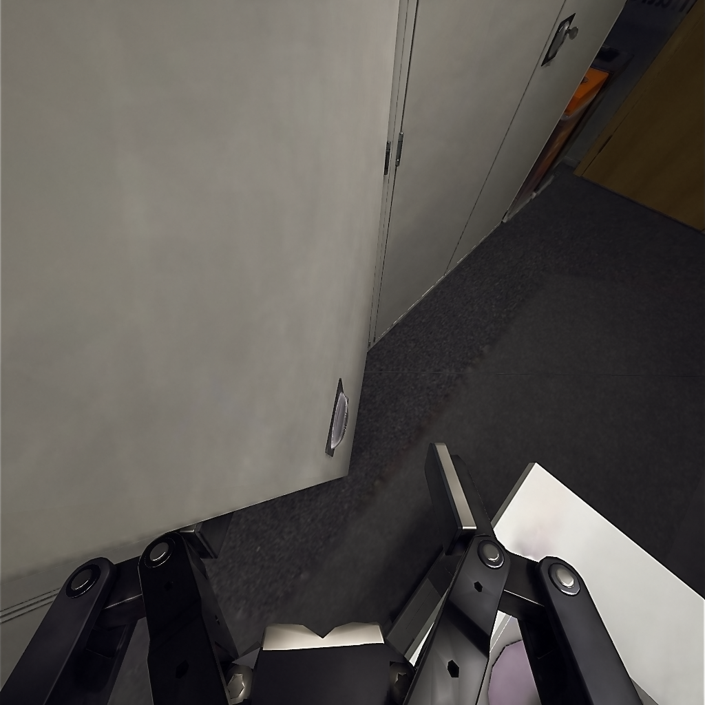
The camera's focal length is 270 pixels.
| more distant of the surface at <323, 211> / the surface at <648, 381> | The surface at <648, 381>. |
| range to the surface at <354, 593> | 1.060 m. |
| nearer the camera, the surface at <260, 387> or the surface at <677, 489> | The surface at <260, 387>. |
